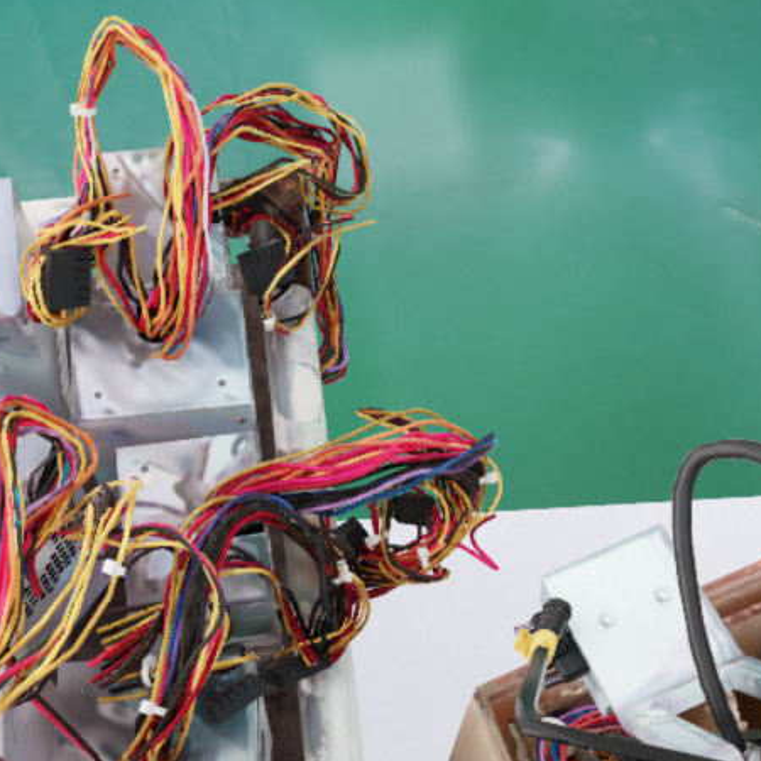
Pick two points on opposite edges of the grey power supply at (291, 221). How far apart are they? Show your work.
Real span ≈ 12.7 cm
Opposite edges: (281, 83), (299, 328)
Apparent span = √((299 − 281)² + (328 − 83)²) = 246 px
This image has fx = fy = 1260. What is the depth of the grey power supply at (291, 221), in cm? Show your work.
Depth = focal length × real span / apparent span = 1260 × 12.7 / 246 = 65.0 cm
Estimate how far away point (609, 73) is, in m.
1.819
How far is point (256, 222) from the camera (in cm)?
72.2
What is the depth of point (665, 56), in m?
1.830
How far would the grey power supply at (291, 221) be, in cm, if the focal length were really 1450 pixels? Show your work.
Depth = focal length × real span / apparent span = 1450 × 12.7 / 246 = 74.9 cm
